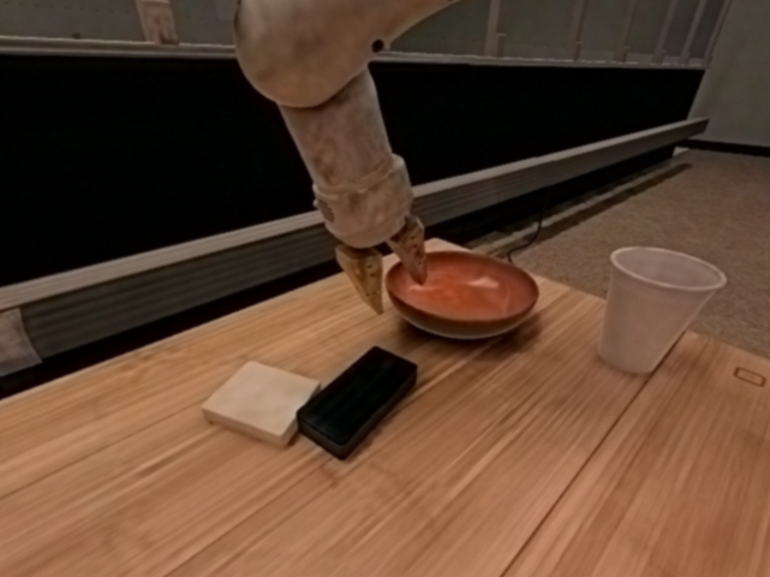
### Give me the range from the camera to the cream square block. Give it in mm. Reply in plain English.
I'd estimate 366 millimeters.

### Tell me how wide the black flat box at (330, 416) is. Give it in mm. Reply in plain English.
Maybe 64 millimeters.

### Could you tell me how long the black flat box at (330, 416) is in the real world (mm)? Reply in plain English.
Somewhere around 130 millimeters.

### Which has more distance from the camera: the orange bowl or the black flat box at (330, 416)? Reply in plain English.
The orange bowl, by depth.

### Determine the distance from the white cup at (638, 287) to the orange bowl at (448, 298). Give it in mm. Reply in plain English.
They're about 243 millimeters apart.

